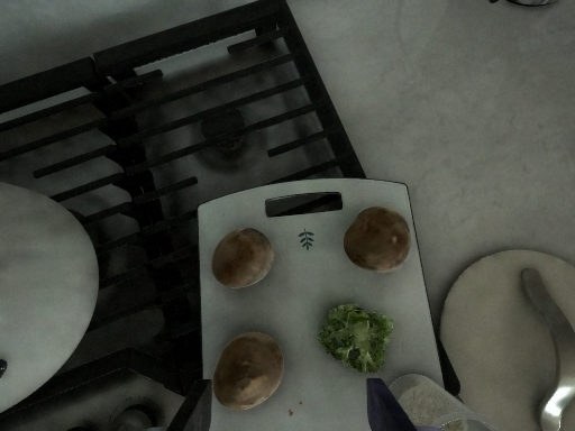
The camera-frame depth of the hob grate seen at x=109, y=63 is 27.9 cm.
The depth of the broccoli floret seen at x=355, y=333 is 18.8 cm.
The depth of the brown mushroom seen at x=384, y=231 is 18.6 cm.
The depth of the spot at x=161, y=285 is 26.5 cm.
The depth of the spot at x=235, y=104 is 26.9 cm.
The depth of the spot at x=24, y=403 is 21.9 cm.
